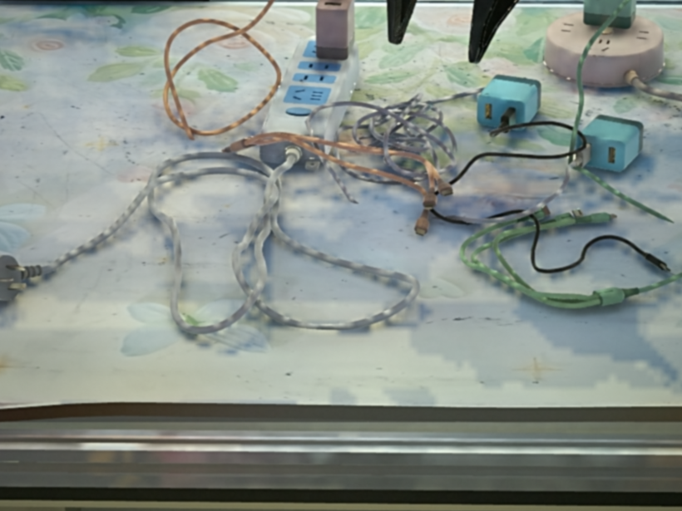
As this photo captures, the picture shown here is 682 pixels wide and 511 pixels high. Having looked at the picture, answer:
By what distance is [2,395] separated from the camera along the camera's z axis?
9.539 ft

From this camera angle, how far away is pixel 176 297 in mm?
3030

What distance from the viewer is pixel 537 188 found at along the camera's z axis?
320.7 cm

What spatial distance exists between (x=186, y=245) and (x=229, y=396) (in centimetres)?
23.6

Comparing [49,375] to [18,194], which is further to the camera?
[18,194]

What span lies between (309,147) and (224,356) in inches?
11.12

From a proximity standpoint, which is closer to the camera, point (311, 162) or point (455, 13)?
point (311, 162)

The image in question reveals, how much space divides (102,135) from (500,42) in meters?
0.369

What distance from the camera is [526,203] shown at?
10.443ft

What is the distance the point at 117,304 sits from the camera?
302.8 centimetres

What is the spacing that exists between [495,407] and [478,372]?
5.1 cm

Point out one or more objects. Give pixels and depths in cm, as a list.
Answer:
- black charging cable (659, 265): 307.7 cm
- power strip cord (275, 189): 317.1 cm
- gray charging cable (411, 104): 327.1 cm
- orange charging cable (222, 23): 330.0 cm

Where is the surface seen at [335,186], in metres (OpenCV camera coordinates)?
(-0.004, -0.053, 3.207)

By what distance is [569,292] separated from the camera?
120.11 inches

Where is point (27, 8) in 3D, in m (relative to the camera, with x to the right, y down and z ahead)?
(-0.263, -0.207, 3.520)

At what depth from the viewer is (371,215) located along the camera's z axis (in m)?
3.162

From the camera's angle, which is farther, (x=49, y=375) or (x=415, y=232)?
(x=415, y=232)

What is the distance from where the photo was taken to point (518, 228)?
3.122 meters
